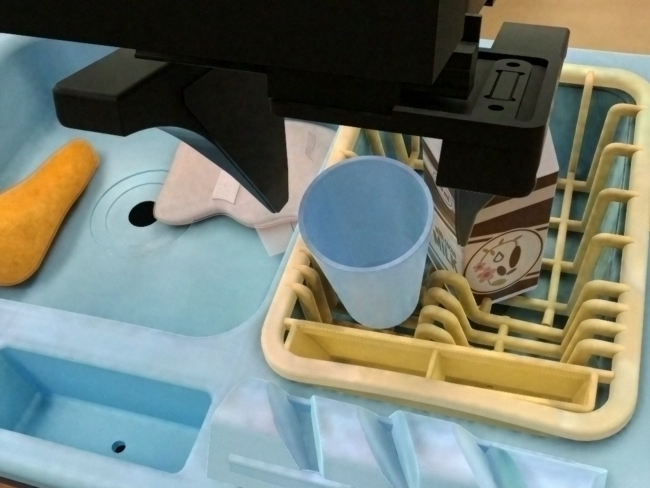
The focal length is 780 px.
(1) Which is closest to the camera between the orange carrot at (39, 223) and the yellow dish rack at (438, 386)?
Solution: yellow dish rack
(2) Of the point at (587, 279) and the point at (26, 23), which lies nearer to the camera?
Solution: point at (26, 23)
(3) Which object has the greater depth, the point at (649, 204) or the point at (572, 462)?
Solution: point at (649, 204)
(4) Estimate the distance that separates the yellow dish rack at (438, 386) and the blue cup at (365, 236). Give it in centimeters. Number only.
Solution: 8.1
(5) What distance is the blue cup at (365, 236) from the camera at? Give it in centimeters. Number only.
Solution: 32.6
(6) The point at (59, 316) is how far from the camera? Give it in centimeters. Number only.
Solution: 31.6
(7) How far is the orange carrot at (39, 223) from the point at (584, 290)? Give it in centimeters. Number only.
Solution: 26.1
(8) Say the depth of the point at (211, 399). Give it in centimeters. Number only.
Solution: 29.0
